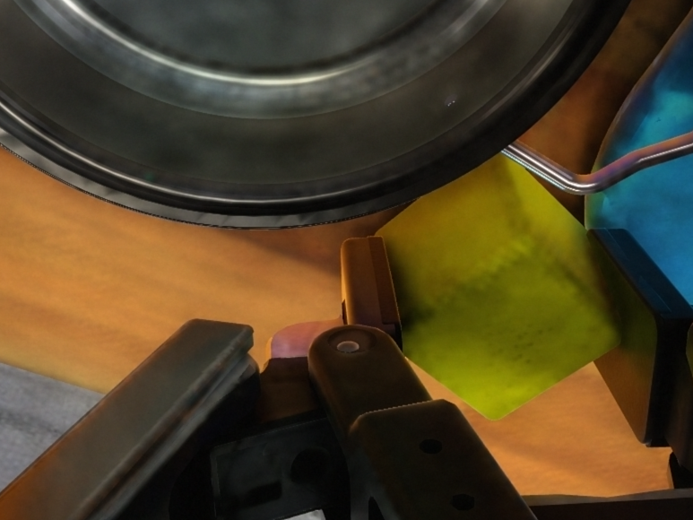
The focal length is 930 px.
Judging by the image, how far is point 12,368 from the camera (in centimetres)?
19.4

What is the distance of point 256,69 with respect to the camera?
15.3 centimetres

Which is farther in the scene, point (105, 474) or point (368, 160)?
point (368, 160)

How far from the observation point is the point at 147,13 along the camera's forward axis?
0.15 meters

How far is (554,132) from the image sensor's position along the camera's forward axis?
16.5cm

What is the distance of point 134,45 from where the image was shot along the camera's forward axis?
14.9 cm

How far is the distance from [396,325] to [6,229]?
0.08 m

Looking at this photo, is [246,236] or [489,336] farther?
[246,236]

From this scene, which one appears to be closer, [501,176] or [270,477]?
[270,477]

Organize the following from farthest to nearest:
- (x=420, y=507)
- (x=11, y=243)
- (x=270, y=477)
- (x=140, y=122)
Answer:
(x=11, y=243)
(x=140, y=122)
(x=270, y=477)
(x=420, y=507)

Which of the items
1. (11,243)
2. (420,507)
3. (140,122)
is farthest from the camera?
(11,243)

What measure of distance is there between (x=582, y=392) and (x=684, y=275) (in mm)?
40

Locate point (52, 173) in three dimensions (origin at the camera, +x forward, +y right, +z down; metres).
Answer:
(0.131, -0.041, -0.012)

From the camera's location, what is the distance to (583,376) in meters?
0.20

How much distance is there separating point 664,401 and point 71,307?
0.371 ft

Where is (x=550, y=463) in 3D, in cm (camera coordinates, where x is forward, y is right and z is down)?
(22.1, 4.8, 4.8)

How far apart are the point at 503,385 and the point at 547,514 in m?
0.06

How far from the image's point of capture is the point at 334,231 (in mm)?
176

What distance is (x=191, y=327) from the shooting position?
0.12 metres

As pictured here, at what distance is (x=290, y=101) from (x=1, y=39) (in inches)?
1.82

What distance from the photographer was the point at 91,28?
0.15 meters

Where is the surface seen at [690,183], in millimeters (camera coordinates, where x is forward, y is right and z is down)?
(162, 59, -13)

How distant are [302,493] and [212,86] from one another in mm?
69
